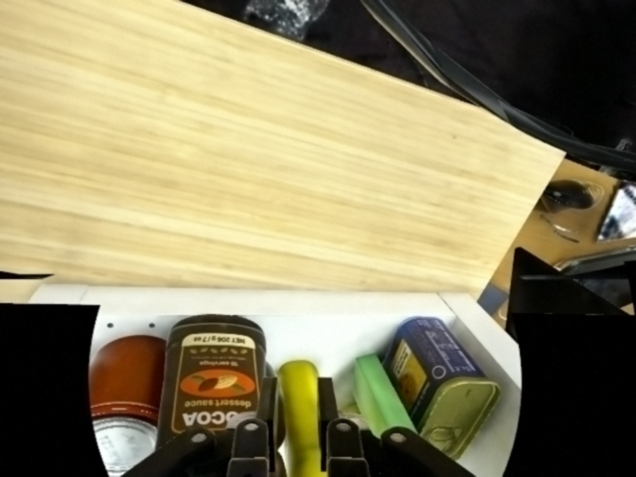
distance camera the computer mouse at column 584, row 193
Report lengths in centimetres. 72.0 cm
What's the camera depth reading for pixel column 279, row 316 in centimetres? 32.3 cm
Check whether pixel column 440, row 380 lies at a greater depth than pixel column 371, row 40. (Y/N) N
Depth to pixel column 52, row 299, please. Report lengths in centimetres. 28.6 cm
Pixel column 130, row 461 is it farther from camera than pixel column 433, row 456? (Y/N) Y
